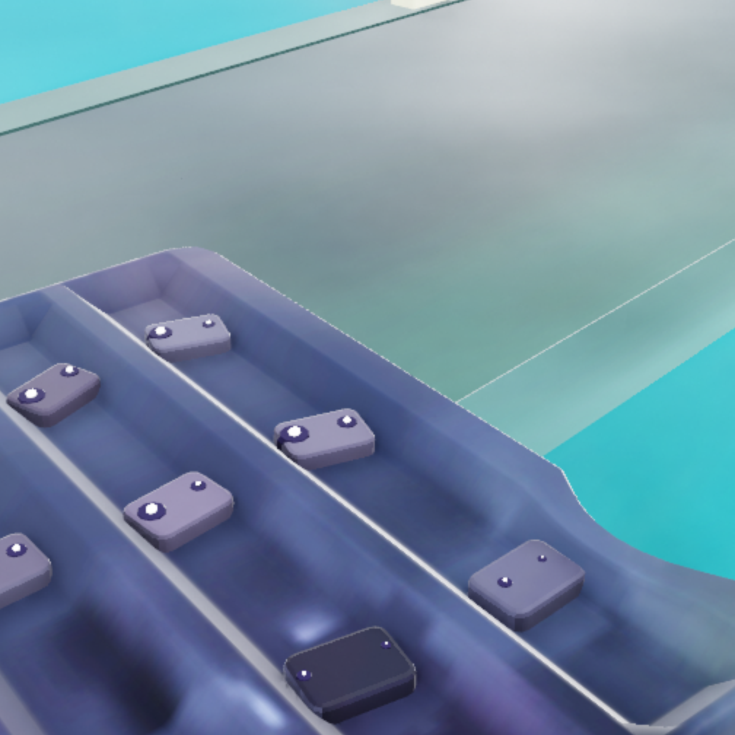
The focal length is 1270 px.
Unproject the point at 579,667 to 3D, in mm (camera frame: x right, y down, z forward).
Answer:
(34, 47, 206)

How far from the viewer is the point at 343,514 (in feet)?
0.746

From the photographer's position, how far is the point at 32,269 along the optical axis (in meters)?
0.609

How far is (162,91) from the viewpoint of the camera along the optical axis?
0.842 metres

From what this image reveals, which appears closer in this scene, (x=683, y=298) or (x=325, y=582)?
(x=325, y=582)

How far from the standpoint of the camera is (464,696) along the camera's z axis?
197mm

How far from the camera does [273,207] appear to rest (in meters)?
0.675

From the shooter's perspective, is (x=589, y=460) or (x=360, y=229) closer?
(x=589, y=460)

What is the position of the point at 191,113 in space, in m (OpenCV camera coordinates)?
(-0.113, -0.164, 0.805)

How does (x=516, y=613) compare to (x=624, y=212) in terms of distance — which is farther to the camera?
(x=624, y=212)

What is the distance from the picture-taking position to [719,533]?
43.6 cm

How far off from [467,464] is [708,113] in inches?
24.54

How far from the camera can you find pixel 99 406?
27.1cm

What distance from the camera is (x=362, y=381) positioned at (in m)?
0.267

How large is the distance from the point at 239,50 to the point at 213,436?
2.343ft

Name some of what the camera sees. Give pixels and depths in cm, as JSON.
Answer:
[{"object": "small rectangular component", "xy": [50, 385], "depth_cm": 27.0}]

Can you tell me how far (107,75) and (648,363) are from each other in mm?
489

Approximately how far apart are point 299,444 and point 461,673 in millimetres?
68
